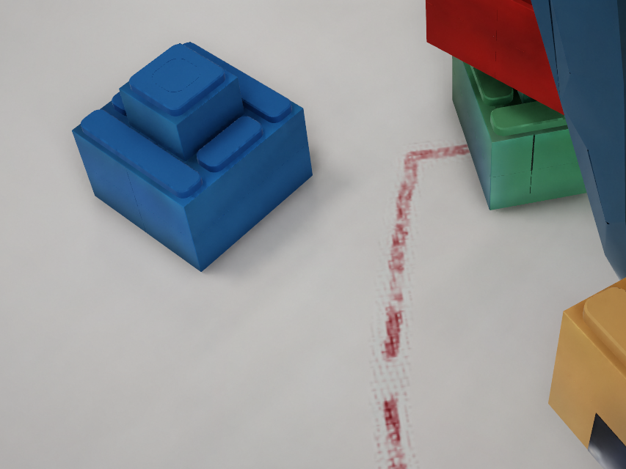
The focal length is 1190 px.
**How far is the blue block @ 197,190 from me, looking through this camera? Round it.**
about 22 cm

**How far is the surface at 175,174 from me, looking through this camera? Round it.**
about 22 cm

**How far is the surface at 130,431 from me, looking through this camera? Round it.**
about 21 cm

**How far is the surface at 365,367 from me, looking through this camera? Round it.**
about 21 cm

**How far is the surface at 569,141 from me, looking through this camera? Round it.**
about 22 cm

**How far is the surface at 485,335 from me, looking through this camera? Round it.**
about 21 cm

